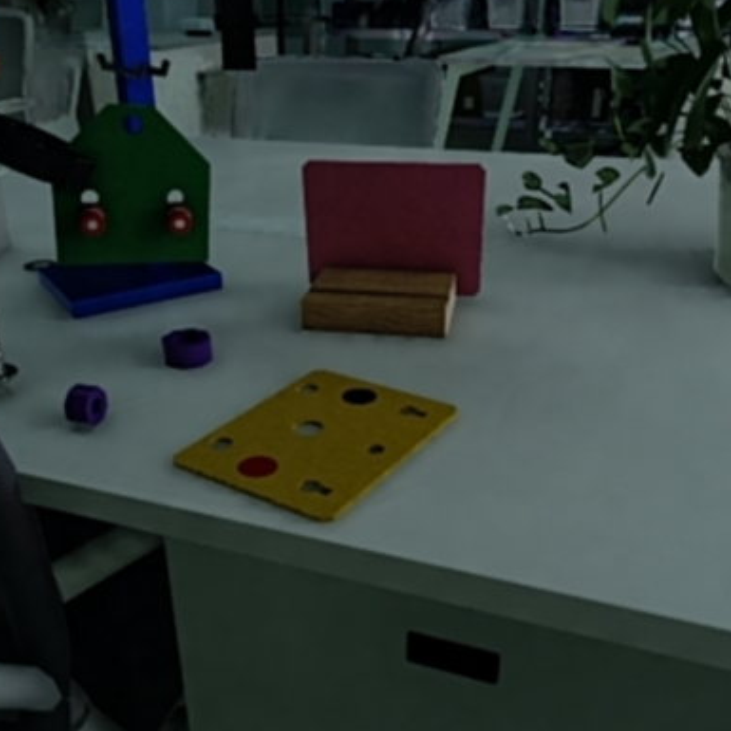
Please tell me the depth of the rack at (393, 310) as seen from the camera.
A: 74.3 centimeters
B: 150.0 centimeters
A
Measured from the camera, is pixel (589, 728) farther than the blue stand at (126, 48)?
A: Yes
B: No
B
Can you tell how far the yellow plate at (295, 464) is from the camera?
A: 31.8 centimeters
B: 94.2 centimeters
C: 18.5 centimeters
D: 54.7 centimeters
D
